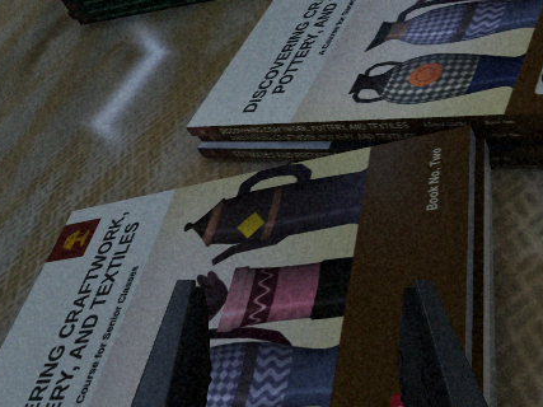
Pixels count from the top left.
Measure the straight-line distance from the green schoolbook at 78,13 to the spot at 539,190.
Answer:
I get 60.3 cm.
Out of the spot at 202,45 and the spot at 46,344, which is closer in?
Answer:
It looks like the spot at 46,344 is nearer.
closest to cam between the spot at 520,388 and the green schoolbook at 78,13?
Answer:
That's the spot at 520,388.
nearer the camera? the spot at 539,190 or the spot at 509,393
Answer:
Should be the spot at 509,393.
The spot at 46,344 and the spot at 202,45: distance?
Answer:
My estimate is 32.1 cm.
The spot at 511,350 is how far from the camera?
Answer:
The depth is 26.7 cm.
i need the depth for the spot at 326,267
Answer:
The camera is 29.9 cm from the spot at 326,267.
